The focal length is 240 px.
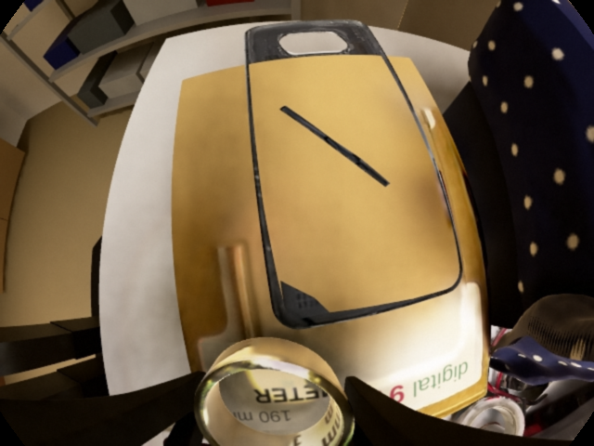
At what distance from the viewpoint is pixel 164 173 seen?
0.514ft

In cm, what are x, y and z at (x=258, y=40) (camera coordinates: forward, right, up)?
(11.3, -2.3, 10.7)

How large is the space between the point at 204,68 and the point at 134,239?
16.0 cm

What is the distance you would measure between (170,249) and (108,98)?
1.425 metres

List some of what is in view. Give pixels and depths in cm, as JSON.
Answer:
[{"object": "white tape roll", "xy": [500, 405], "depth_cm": 9.7}, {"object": "thin black strip", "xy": [376, 176], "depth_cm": 9.2}, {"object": "cardboard box", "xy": [212, 165], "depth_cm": 9.5}]

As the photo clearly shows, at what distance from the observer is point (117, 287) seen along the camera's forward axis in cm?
13.9

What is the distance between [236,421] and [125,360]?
12.7 centimetres

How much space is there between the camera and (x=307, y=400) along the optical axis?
0.249 ft

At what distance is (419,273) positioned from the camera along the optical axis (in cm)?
8.4

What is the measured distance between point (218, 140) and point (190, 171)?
0.018 meters

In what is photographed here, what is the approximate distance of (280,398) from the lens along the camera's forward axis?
7.6 cm

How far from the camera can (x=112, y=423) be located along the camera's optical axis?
0.022 metres

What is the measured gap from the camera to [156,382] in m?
0.125

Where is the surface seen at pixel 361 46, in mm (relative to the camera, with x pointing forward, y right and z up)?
(112, 38, 102)

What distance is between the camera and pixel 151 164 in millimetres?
158

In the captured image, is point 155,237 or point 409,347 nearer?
point 409,347

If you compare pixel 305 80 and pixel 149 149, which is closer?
pixel 305 80

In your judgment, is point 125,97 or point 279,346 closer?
point 279,346
